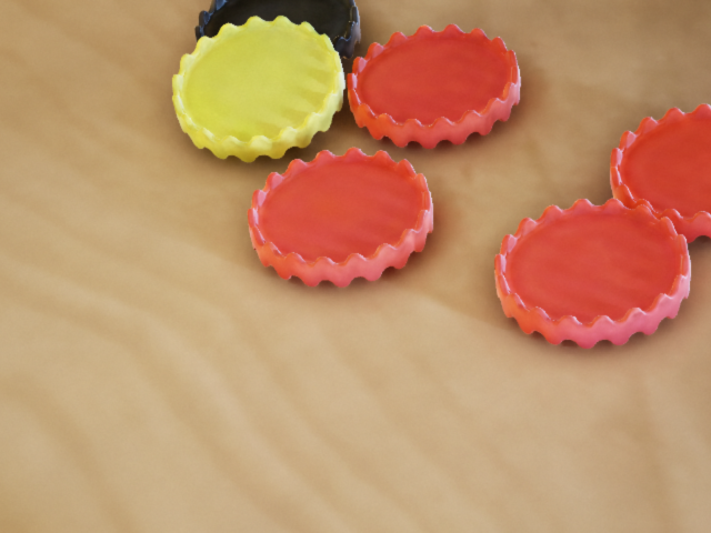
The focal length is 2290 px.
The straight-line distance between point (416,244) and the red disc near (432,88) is 0.045 m.
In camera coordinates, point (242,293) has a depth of 0.392 m.
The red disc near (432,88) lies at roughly 0.425 m from the camera.
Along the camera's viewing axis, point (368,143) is 0.422 m out.
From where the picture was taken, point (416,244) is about 0.391 m away.
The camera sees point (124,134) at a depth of 0.433 m.
